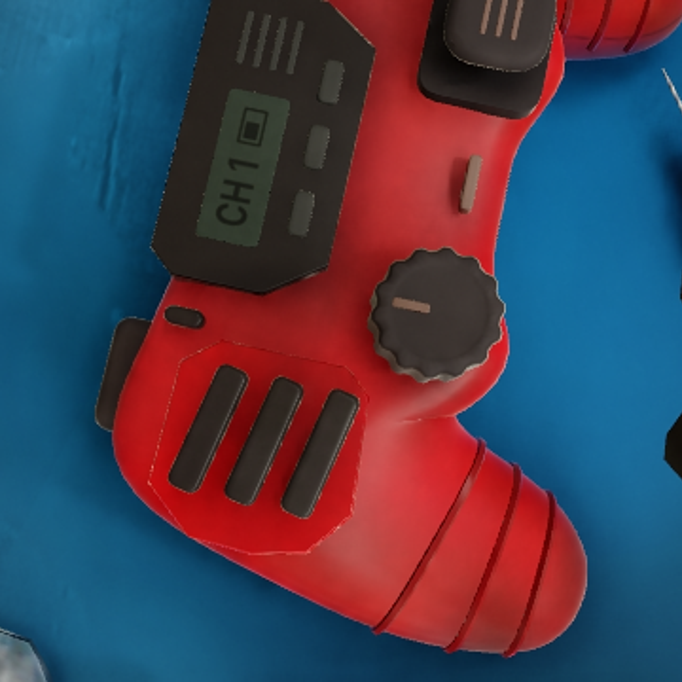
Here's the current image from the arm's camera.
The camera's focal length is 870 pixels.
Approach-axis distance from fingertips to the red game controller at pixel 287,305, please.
Roughly 42 mm
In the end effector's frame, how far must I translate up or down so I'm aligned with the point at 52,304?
19 mm down
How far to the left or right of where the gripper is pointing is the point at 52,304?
54 mm left
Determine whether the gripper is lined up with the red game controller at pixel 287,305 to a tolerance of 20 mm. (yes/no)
Yes
